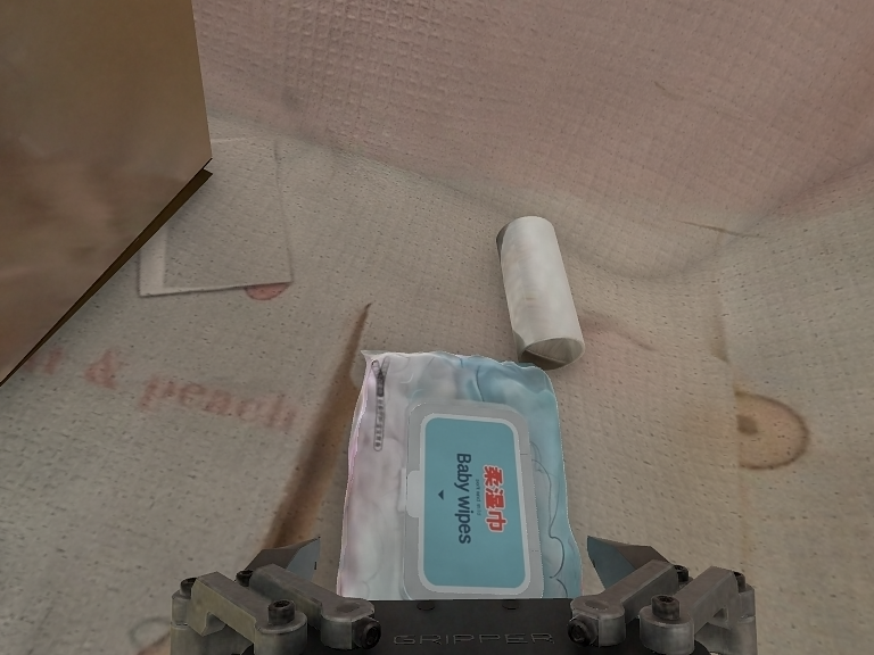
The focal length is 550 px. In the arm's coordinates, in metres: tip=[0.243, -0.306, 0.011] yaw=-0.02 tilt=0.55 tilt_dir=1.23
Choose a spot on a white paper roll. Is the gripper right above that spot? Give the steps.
White paper roll: pixel (545, 278)
Going straight down, the gripper lands at: (440, 546)
Error right in the image: about 0.071 m
Error up in the image: about 0.164 m
Image right, in the arm's axes = (cos(yaw), sin(yaw)) = (cos(-0.02), sin(-0.02)) = (1.000, -0.020)
Image up, in the arm's axes = (-sin(yaw), cos(yaw)) = (0.020, 1.000)
Move = error right * image right + error up * image up = 0.071 * (1.000, -0.020) + 0.164 * (0.020, 1.000) = (0.074, 0.163) m
New position = tip + move = (0.243, -0.306) + (0.074, 0.163) = (0.317, -0.143) m
Distance to move = sqrt(0.074^2 + 0.163^2) = 0.179 m
Lined up (within 0.02 m)? 0.179 >= 0.02, so no
